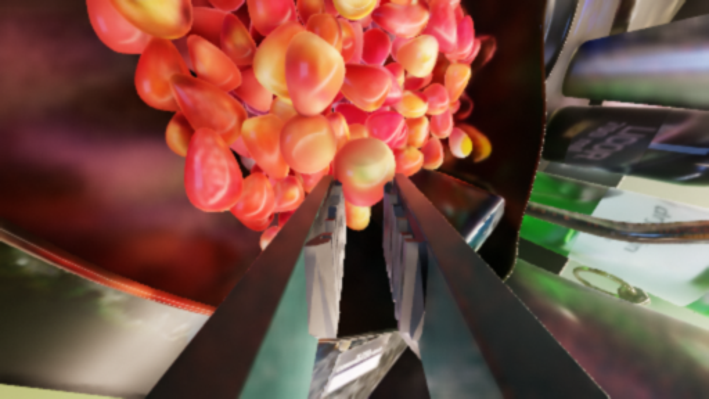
camera-to-orange-red fruit near <201, 101> distance: 3.1 in.
the red strawberry near <297, 136> depth from viewpoint: 3.3 in.
the small rounded fruit near <423, 130> camera depth: 6.2 in.
the point at <499, 45>/the point at <94, 376> closer to camera: The point at <94, 376>.
distance camera to the point at <594, 340>: 5.7 in.
closest to lens, the point at <182, 197> or the point at <514, 56>: The point at <182, 197>.
farther item, the point at <650, 342> vs the point at <9, 230>: The point at <650, 342>.
